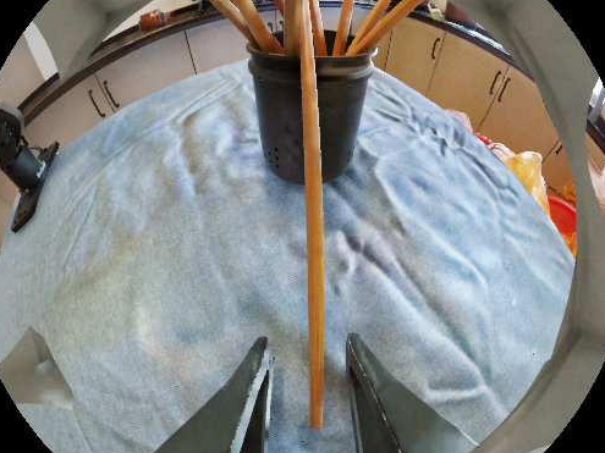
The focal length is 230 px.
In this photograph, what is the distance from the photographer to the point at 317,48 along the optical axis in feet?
0.430

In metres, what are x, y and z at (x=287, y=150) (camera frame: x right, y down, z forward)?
(-0.010, -0.050, 0.148)

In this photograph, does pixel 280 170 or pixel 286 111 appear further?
pixel 280 170

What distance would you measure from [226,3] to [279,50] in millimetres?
53

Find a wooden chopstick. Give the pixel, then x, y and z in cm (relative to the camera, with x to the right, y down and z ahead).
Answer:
[315, 200], at (0.5, -1.0, 8.6)

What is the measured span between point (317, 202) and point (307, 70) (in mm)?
59

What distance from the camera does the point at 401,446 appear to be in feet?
0.102

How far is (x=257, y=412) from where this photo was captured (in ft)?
0.225

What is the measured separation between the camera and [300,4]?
6.0cm

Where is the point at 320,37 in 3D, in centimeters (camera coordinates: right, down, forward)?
(1.4, -13.4, 12.5)

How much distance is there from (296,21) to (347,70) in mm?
41

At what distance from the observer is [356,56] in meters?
0.093

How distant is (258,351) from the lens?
78 millimetres

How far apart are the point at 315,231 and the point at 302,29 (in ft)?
0.321

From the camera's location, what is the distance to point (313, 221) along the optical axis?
8.7cm

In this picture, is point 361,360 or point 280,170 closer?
point 361,360

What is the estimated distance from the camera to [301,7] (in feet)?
0.206
